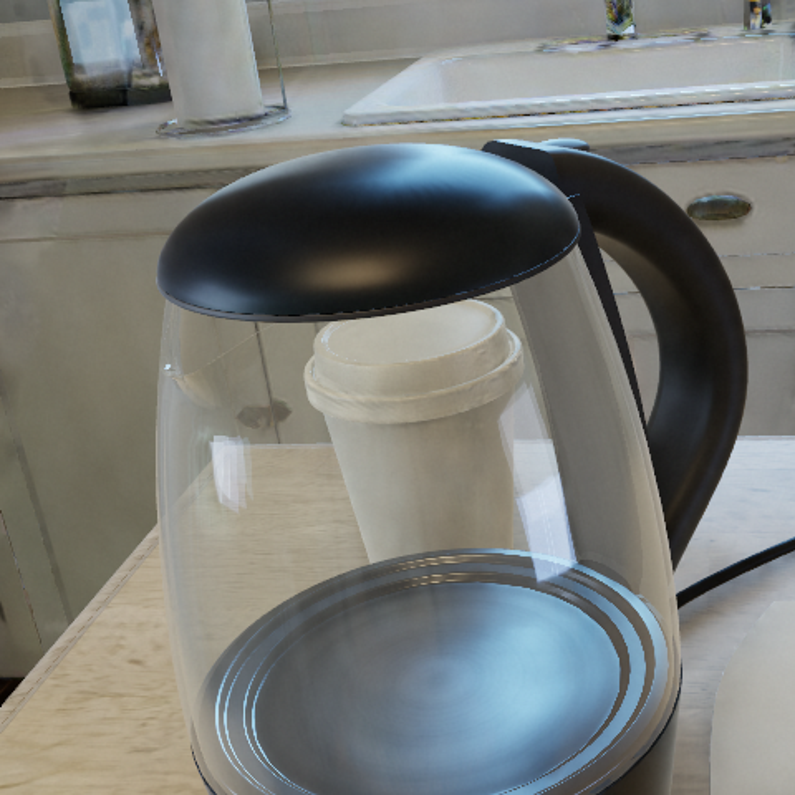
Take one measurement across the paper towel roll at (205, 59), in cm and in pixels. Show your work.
Physical span ≈ 11.2 cm
Edge pixels: (165, 67), (253, 51)
Apparent span = sqrt((253 - 165)^2 + (67 - 51)^2) = 89 px
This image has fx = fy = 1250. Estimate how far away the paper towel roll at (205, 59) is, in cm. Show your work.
Distance = focal length * physical span / apparent span = 1250 * 11.2 / 89 = 157.3 cm
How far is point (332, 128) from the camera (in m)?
1.551
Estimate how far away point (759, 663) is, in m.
0.448
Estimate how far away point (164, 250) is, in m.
0.325
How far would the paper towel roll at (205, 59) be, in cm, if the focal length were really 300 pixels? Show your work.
Distance = focal length * physical span / apparent span = 300 * 11.2 / 89 = 37.8 cm
